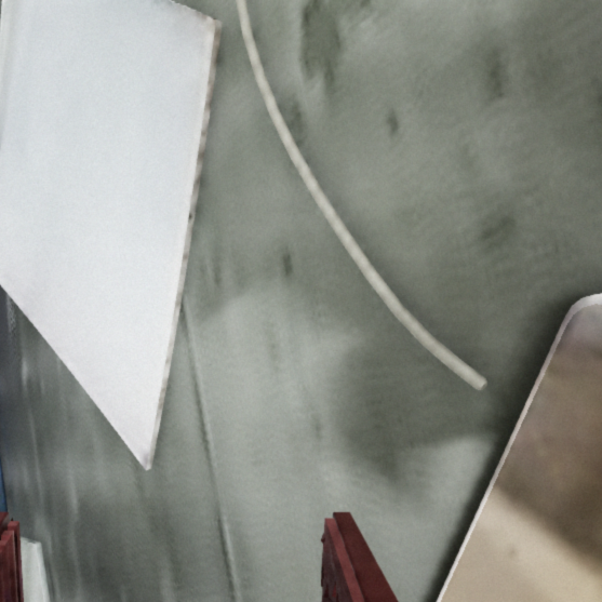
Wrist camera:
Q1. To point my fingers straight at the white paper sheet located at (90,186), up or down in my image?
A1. up

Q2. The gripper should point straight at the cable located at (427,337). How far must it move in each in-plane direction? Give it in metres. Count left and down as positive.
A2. -0.06, -0.04

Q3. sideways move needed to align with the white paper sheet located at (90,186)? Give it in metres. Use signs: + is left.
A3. +0.05

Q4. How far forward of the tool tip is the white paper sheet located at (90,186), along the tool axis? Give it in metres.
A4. 0.17

